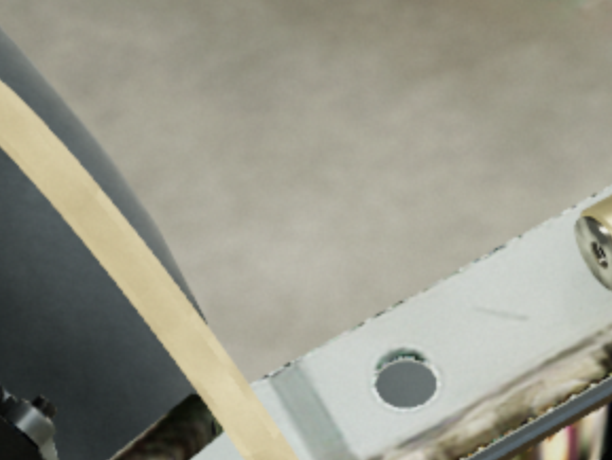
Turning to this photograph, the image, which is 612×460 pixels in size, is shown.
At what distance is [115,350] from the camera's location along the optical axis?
1.719m

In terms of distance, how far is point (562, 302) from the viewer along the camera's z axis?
1.234 meters

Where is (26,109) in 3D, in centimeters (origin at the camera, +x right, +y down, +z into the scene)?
(-6.1, -2.6, 111.9)

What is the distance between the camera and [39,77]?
5.973ft

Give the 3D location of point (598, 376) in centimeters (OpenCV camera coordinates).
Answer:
(7.0, 3.5, 122.0)

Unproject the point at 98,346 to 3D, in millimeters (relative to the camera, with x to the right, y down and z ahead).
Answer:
(-70, 39, 1718)

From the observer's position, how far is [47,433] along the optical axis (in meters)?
1.049

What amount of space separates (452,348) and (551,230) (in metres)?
0.043

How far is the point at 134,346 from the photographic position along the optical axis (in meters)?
1.724

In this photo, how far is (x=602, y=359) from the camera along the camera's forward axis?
1.223m

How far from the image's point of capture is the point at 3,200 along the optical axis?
1752 millimetres

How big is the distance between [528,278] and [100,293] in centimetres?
51.0

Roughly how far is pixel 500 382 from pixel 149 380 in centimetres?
50.8

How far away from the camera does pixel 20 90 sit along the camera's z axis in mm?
1799

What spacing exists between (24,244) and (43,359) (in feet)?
0.163

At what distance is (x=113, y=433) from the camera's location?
169.7 cm
